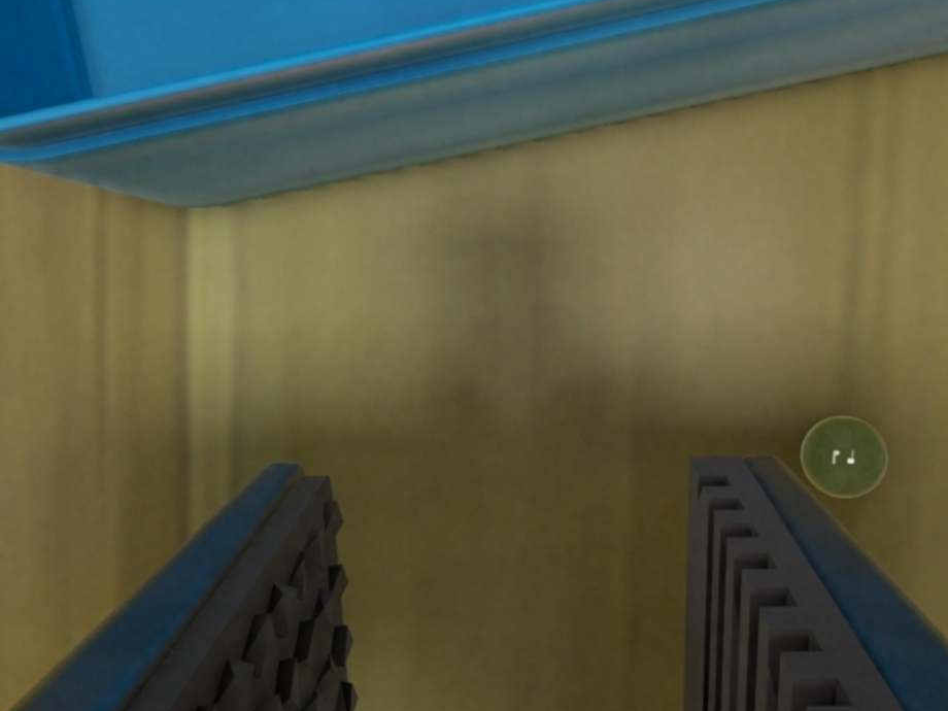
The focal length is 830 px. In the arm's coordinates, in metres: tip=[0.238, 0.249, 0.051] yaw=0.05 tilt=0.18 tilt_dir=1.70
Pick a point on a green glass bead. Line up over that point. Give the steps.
Green glass bead: pixel (837, 456)
Where the gripper would land: (544, 428)
Offset right in the picture ≈ 0.050 m
Offset up in the picture ≈ -0.003 m
Picture right, in the arm's axes = (cos(yaw), sin(yaw)) = (cos(0.05), sin(0.05)) = (0.999, 0.050)
Picture up, in the arm's axes = (-sin(yaw), cos(yaw)) = (-0.050, 0.999)
Move = offset right × picture right + offset up × picture up = 0.050 × (0.999, 0.050) + (-0.003) × (-0.050, 0.999) = (0.050, 0.000) m
New position = tip + move = (0.238, 0.249) + (0.050, 0.000) = (0.288, 0.249) m
Length of the move = √(0.050² + 0.000²) = 0.050 m
Lined up to begin with (within 0.02 m)? 0.050 ≥ 0.02, so no
